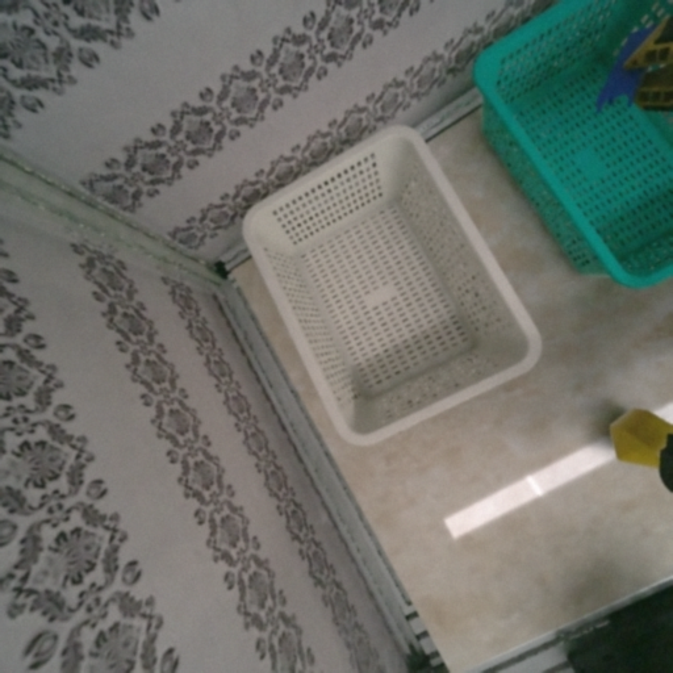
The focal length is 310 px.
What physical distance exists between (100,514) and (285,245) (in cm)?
39.8

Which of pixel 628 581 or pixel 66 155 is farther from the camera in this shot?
pixel 628 581

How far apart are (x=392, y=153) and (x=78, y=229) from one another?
38.8 cm

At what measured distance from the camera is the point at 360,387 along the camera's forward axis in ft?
1.62

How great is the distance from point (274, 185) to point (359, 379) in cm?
32.6

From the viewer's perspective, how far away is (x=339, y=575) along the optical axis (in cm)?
45.5

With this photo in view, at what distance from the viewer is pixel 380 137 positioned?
16.08 inches

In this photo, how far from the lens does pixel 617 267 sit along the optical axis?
356mm

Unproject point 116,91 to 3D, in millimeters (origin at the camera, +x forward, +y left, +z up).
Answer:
(272, 191, 212)

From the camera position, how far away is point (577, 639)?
0.43 meters

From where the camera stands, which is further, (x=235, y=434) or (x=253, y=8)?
(x=235, y=434)

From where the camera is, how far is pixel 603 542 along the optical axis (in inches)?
16.91

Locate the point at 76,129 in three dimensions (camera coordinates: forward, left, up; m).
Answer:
(0.282, 0.233, 0.186)

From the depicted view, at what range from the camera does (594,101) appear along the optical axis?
46.9 cm

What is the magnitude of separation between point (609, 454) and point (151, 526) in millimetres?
555

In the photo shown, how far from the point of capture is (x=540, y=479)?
1.467ft

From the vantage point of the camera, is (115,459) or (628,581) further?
(628,581)
